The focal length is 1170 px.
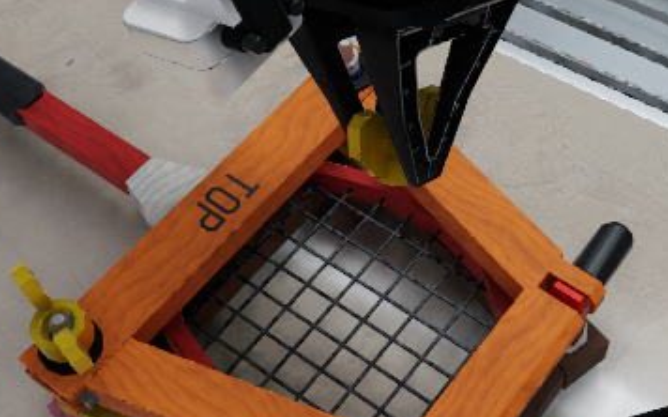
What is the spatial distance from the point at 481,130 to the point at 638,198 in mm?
90

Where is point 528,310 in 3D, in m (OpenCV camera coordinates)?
(0.082, 0.043, 0.490)

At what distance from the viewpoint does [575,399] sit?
1.722 feet

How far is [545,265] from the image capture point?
501 mm

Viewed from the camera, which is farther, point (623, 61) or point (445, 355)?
point (623, 61)

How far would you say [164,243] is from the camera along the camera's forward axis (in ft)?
1.688

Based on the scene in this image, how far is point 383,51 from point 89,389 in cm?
19.2

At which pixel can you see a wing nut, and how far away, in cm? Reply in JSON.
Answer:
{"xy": [44, 305], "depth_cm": 47.3}

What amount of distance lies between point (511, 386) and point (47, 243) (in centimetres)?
25.2

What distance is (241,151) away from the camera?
0.541 metres

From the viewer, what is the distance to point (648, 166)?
0.596 meters

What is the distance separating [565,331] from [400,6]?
0.173 meters

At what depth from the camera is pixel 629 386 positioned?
1.728 ft

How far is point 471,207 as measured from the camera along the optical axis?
0.520 m

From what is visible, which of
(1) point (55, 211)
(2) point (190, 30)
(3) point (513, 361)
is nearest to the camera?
(2) point (190, 30)

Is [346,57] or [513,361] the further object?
[346,57]

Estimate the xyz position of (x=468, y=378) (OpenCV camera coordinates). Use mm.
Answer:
(55, 69, 473)

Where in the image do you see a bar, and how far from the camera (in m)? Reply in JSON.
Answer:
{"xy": [235, 194], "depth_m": 0.528}

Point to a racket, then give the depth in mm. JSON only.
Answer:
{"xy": [408, 209], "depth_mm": 549}

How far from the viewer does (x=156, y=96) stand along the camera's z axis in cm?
64.3
